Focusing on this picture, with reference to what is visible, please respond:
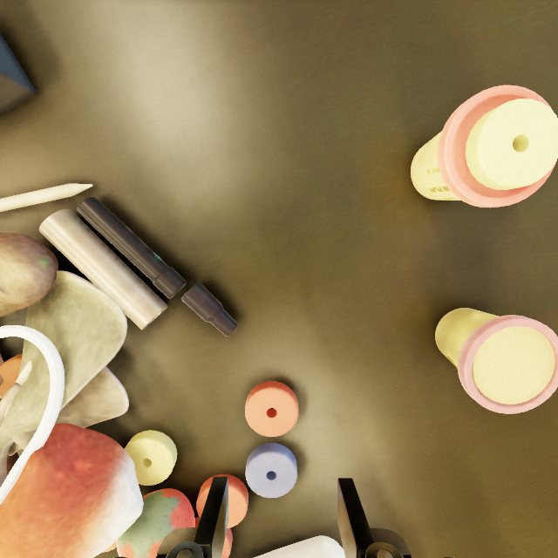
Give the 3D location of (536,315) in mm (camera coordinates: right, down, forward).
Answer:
(178, 25, 228)

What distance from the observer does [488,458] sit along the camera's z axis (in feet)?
0.803

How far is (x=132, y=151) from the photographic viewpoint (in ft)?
0.686

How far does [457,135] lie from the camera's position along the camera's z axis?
156 millimetres

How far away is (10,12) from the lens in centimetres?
19.6

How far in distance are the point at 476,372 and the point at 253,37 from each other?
0.233m

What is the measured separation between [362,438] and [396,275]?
0.122 m

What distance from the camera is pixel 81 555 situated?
181 millimetres

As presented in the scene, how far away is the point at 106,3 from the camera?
19.6 cm

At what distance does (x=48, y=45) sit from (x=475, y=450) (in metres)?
0.394

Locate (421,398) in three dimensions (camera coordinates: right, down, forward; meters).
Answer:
(0.103, 0.086, 0.237)

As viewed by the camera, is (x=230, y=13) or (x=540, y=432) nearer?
(x=230, y=13)

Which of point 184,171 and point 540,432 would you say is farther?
point 540,432

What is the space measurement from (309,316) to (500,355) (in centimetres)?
11.1

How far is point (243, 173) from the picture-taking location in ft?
0.694

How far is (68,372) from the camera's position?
19.7 centimetres

